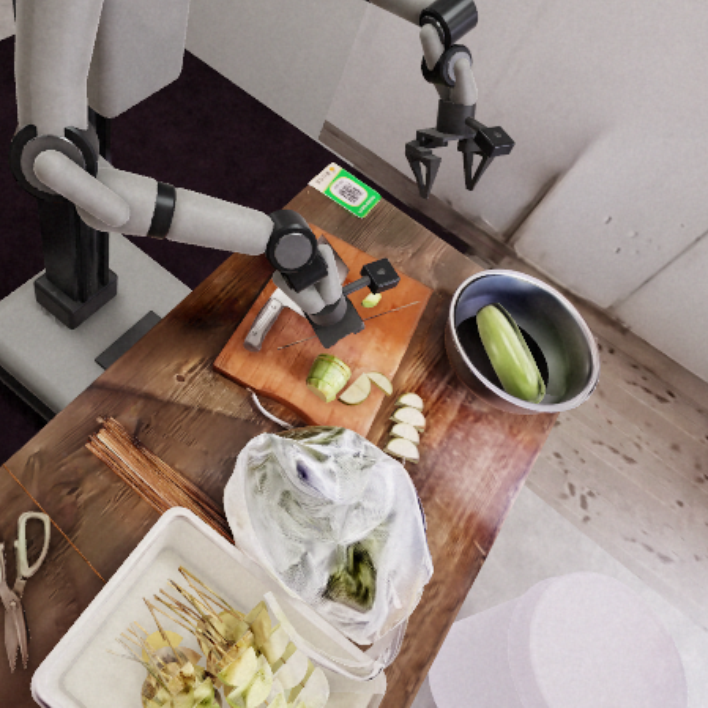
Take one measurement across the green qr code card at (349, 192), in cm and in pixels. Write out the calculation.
Physical size ~ 12.6 cm
Edge pixels: (320, 172), (373, 208)
Size in pixels = sqrt((373 - 320)**2 + (208 - 172)**2) = 64 px
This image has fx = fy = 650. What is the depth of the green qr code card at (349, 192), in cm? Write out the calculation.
Distance = focal length * physical size / size in pixels = 650 * 12.6 / 64 = 128.0 cm
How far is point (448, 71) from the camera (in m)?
0.930
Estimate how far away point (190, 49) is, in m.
2.504
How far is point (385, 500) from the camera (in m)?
0.879
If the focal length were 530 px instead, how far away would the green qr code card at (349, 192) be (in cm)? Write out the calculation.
Distance = focal length * physical size / size in pixels = 530 * 12.6 / 64 = 104.3 cm
